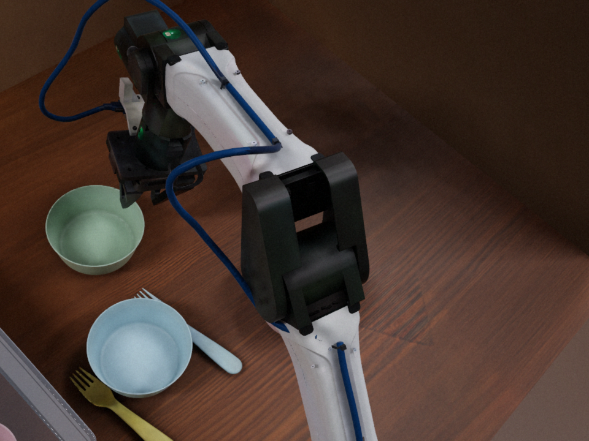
Q1. Depth reading at pixel x=40, y=56, in cm? Leave out the unit.
A1. 112.8

Q2. Depth reading at the light blue fork at x=221, y=358, in cm? Leave out the unit.
A2. 95.7

Q3. Depth reading at the yellow fork at x=144, y=430, in cm? Leave out the unit.
A3. 89.4

Q4. Depth reading at pixel x=111, y=334, in cm? Leave out the unit.
A4. 95.3

Q5. Depth reading at the green bowl at x=74, y=225, in cm? Leave out the unit.
A5. 102.5

Q6. Depth reading at pixel x=237, y=312, in cm? Leave out the unit.
A6. 100.3

